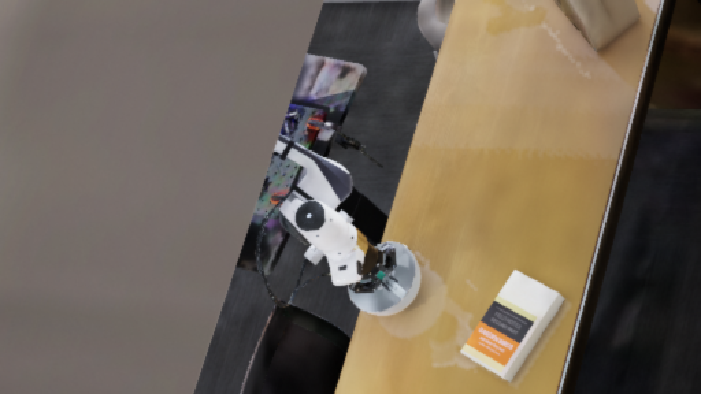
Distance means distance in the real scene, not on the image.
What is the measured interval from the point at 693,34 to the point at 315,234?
1.182 meters

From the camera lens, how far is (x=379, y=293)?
4408 mm

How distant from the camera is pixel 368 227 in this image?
5102 mm

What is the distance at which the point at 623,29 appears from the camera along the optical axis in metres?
4.394

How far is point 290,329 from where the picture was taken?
14.358ft

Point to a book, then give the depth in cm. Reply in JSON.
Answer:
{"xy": [500, 346], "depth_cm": 414.3}

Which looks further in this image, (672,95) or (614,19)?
(672,95)

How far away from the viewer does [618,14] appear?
434.0 cm

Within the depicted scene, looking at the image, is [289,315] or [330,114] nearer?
[289,315]

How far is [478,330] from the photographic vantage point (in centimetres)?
419.1

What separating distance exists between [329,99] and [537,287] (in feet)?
3.076

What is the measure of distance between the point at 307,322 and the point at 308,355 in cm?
7.6

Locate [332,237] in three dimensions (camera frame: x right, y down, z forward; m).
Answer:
(-0.039, 0.086, 4.106)

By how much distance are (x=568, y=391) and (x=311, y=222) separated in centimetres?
65.4

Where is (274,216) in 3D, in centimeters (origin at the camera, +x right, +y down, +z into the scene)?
(-18.7, 4.9, 475.9)

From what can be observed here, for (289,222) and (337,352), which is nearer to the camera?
(289,222)

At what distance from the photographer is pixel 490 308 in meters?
4.200

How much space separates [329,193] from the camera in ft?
13.674
